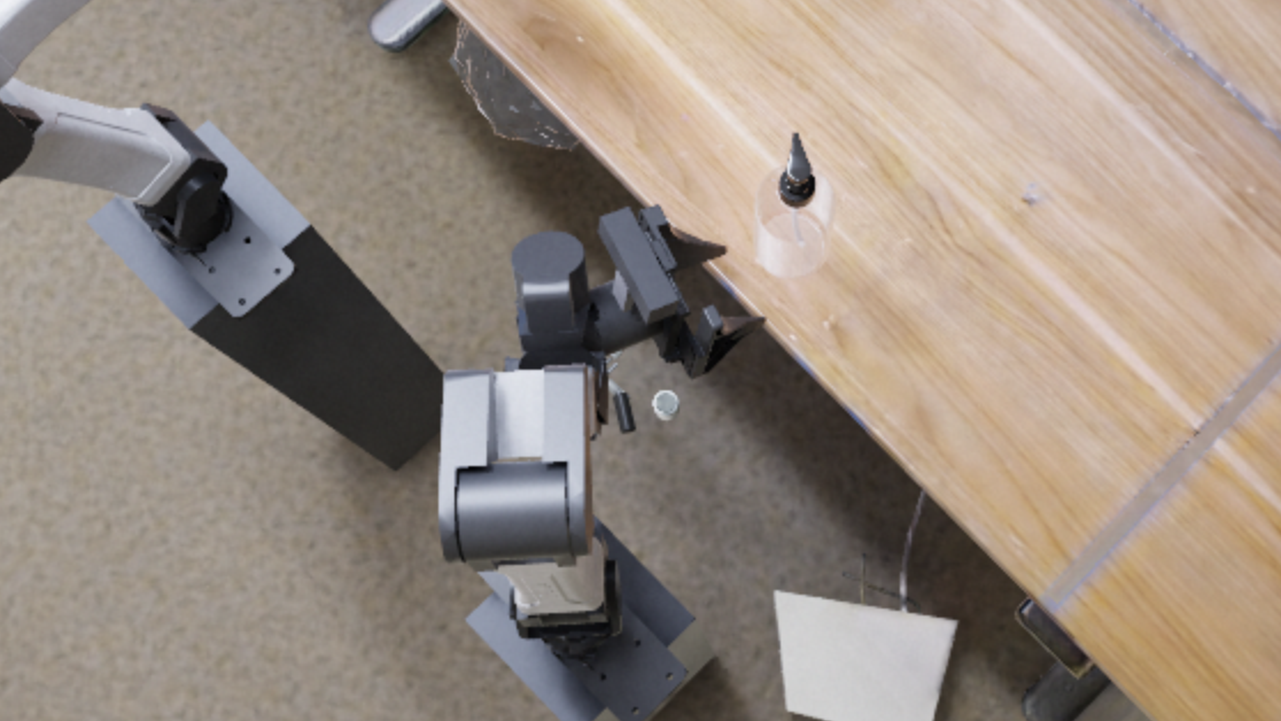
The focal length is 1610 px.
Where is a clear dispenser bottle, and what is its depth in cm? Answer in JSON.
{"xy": [795, 235], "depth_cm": 134.1}
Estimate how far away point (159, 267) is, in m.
1.437
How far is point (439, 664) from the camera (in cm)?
220.9
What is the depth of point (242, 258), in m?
1.426
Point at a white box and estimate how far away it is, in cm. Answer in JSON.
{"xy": [884, 685], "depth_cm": 215.5}
